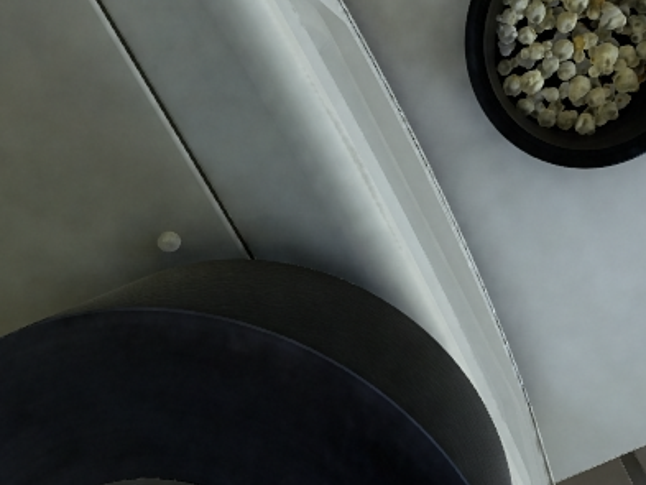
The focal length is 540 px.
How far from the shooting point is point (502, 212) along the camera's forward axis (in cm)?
44.3

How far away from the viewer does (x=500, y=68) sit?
40.1 cm

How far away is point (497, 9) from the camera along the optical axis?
1.244 feet

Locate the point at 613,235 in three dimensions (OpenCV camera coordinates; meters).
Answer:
(0.256, -0.006, 0.425)

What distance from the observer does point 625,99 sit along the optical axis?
38.3 cm

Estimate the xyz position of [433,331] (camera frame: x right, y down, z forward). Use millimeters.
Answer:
(35, 27, 162)

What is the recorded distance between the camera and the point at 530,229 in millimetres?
441

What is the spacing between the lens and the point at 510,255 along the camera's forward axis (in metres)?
0.451

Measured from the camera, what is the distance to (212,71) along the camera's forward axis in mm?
153

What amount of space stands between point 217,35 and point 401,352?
0.095m

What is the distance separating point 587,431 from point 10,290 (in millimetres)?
481

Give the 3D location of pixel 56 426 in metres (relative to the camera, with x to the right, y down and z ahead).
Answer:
(-0.053, 0.039, 0.130)

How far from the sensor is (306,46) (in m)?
0.181

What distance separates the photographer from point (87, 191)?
0.557 feet

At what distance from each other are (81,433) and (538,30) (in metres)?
0.396
